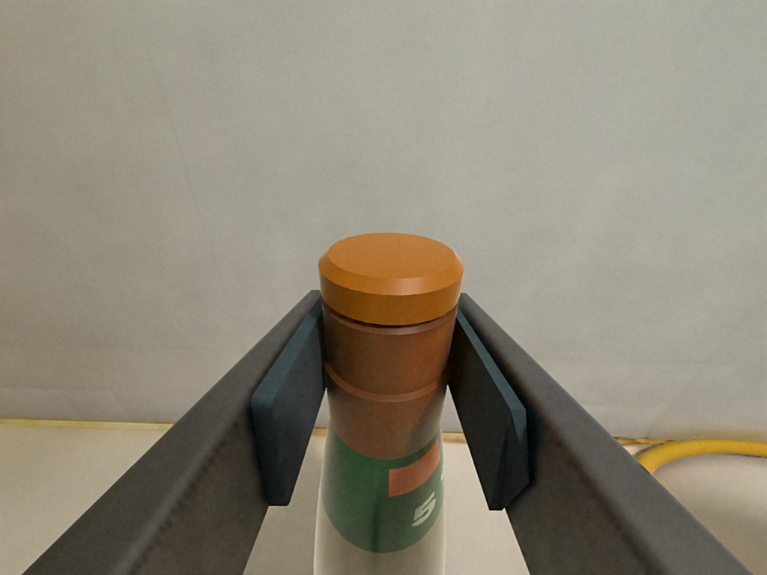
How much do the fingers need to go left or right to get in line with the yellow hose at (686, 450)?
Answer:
Estimate: 32.5 centimeters to the right.
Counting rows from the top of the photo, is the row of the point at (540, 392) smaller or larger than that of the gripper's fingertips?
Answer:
The row number is larger for the point at (540, 392).
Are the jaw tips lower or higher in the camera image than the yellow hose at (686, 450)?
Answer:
The jaw tips are higher in the camera image.
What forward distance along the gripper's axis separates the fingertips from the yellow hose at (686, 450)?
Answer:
14.8 centimeters or so.
